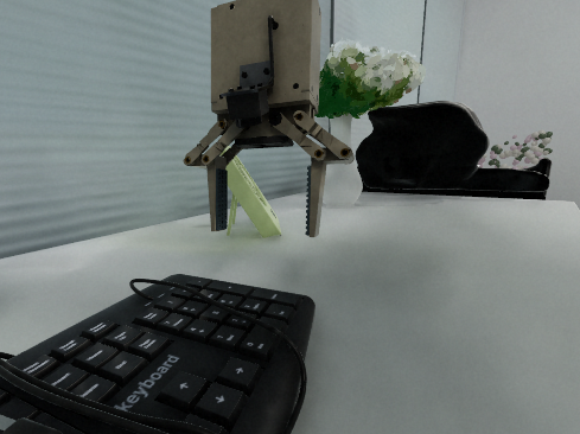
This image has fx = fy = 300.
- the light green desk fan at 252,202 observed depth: 44.3cm
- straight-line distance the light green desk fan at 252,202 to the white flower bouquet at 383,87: 36.3cm
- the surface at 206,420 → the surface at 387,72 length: 61.9cm
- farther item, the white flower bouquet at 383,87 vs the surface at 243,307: the white flower bouquet at 383,87
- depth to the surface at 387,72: 58.9cm
